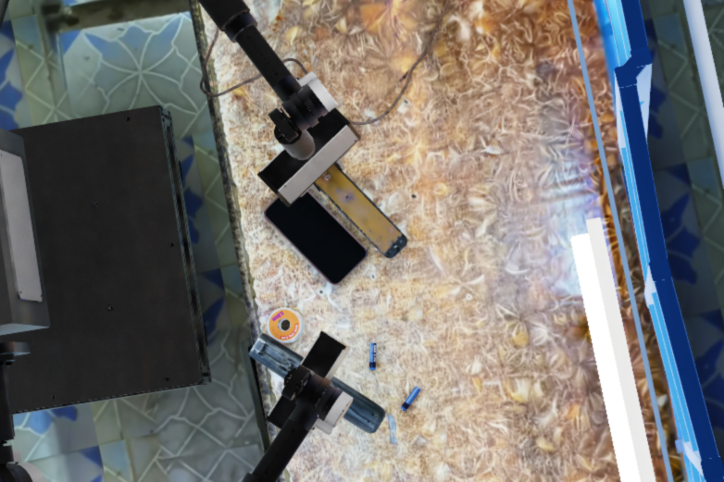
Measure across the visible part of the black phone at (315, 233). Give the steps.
Real span ≈ 7.8 cm
Opposite edges: (298, 251), (334, 215)
Apparent span = √((334 − 298)² + (251 − 215)²) = 51 px
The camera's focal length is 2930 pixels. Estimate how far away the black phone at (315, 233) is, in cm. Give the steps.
Distance = focal length × real span / apparent span = 2930 × 7.8 / 51 = 448.1 cm
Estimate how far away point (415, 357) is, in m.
4.500
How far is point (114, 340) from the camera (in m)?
5.227
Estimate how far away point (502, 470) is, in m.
4.466
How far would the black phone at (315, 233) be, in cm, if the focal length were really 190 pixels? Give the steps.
Distance = focal length × real span / apparent span = 190 × 7.8 / 51 = 29.1 cm
